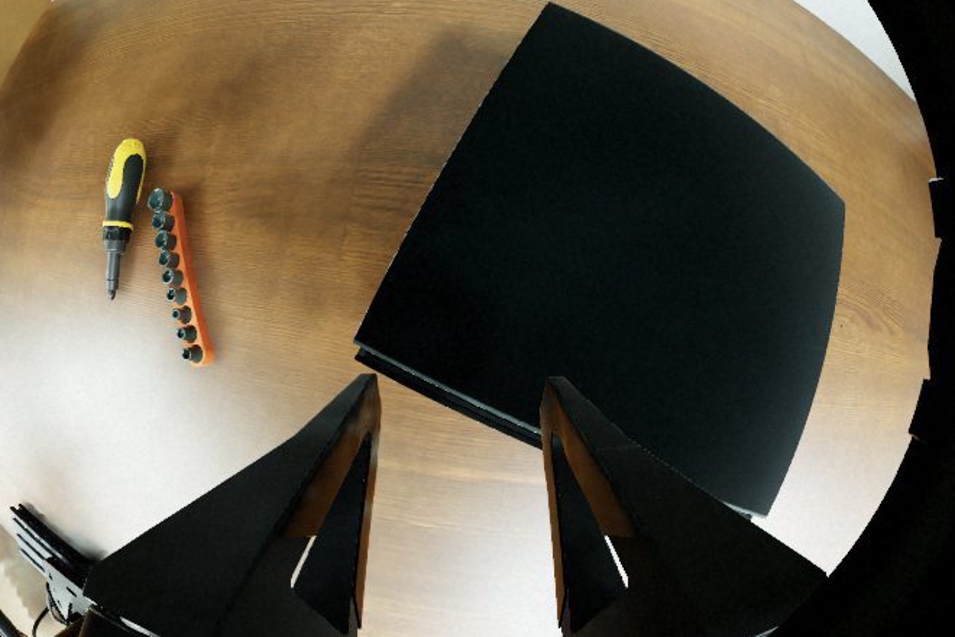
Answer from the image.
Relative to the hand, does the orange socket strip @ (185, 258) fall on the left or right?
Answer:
Left, judging by the image.
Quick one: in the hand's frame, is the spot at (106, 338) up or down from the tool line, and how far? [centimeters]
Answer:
It's 5.6 centimeters down.
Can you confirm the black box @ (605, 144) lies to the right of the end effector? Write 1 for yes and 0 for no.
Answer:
1
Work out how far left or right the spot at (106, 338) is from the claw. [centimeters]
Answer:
Roughly 26.7 centimeters left for the spot at (106, 338).
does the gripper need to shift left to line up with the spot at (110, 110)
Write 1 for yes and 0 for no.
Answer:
1
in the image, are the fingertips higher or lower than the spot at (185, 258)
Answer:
The fingertips are lower in the image.
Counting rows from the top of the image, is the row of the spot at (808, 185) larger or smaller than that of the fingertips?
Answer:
The row number is smaller for the spot at (808, 185).
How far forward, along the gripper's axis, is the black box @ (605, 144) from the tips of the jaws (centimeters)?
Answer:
7.8 centimeters or so.
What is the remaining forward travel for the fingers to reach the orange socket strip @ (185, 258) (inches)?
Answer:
It's 4.7 inches.
